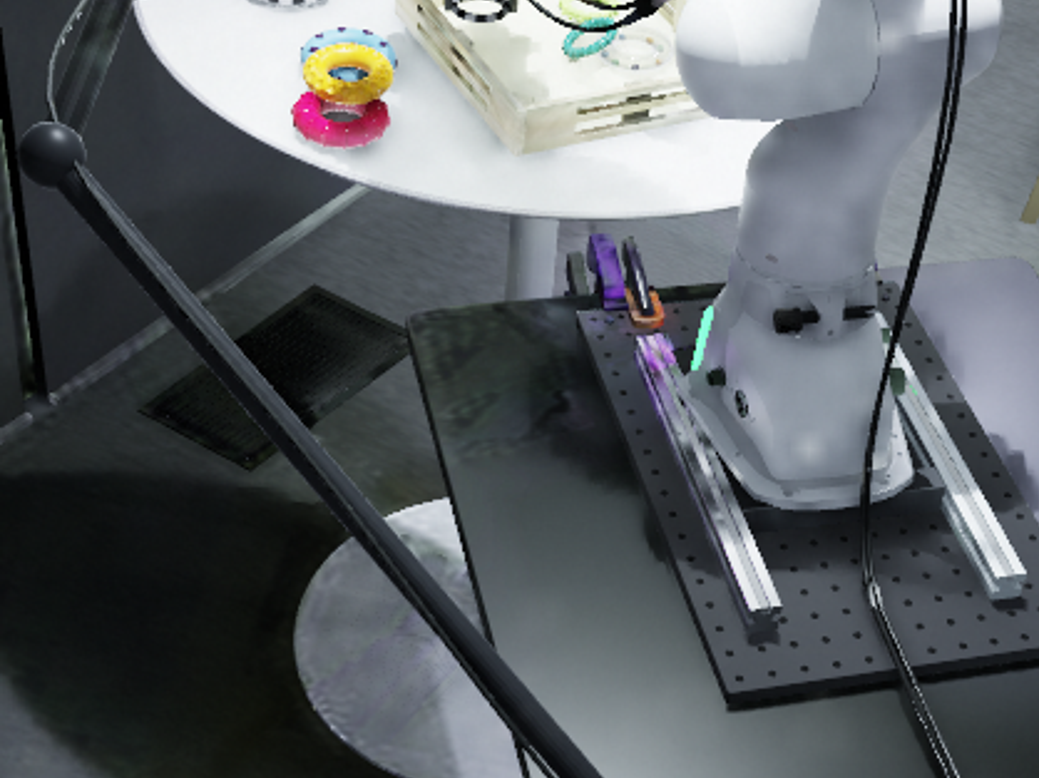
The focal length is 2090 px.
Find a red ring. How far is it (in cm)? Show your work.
Pixel: (339, 135)
Endpoints: (293, 118), (389, 125)
Span in the image = √((389 − 293)² + (125 − 118)²) = 96 px
True span ≈ 9.2 cm
Depth = focal length × true span ÷ span in the image = 2090 × 9.2 ÷ 96 = 200.3 cm
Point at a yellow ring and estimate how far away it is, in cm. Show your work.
Pixel: (314, 80)
Endpoints: (303, 73), (395, 73)
Span in the image = 395 − 303 = 92 px
True span ≈ 9.0 cm
Depth = focal length × true span ÷ span in the image = 2090 × 9.0 ÷ 92 = 204.5 cm
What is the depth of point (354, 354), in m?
3.48
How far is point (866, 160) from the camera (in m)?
1.56
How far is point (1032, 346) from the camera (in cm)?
188.9
